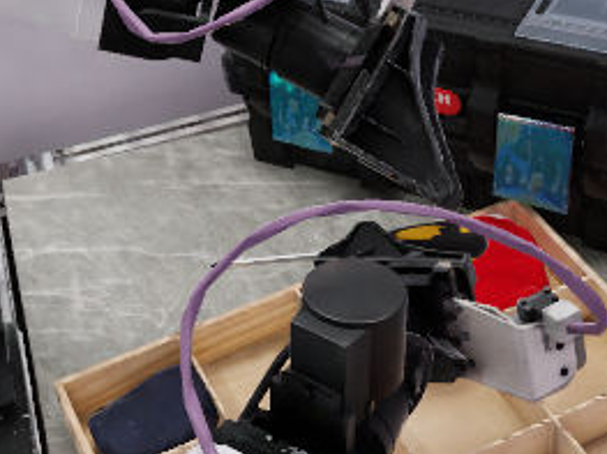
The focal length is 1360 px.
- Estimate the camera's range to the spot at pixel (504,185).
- 1211mm
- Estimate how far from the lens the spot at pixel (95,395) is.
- 1156mm
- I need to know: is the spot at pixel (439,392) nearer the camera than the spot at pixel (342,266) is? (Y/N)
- N
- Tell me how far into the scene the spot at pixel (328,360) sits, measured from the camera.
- 720mm
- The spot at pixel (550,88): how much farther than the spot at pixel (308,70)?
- 227mm
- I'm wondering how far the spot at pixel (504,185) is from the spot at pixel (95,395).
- 397mm
